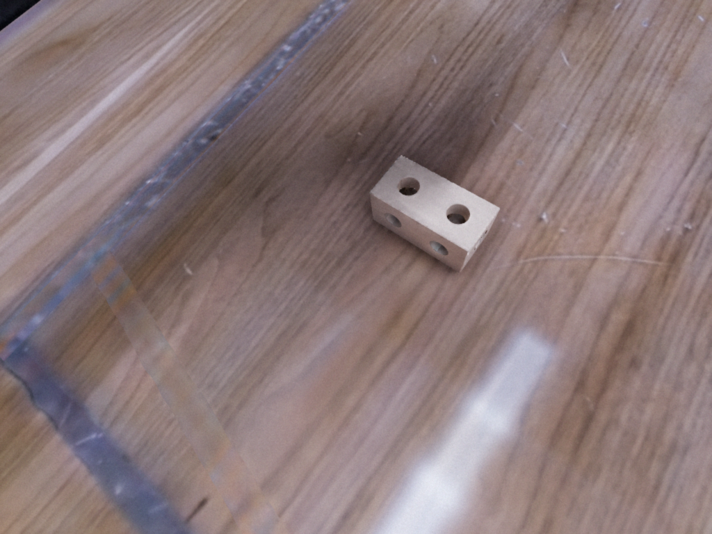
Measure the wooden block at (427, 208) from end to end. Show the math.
True size ≈ 6.2 cm
Edge pixels: (380, 179), (481, 241)
Apparent size = sqrt((481 - 380)^2 + (241 - 179)^2) = 119 px
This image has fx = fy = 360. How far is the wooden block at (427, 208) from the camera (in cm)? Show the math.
Depth = focal length * true size / apparent size = 360 * 6.2 / 119 = 18.8 cm
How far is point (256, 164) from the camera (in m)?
0.246
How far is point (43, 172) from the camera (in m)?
0.266
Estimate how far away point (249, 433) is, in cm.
18.4
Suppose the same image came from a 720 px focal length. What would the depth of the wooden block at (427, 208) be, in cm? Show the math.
Depth = focal length * true size / apparent size = 720 * 6.2 / 119 = 37.5 cm
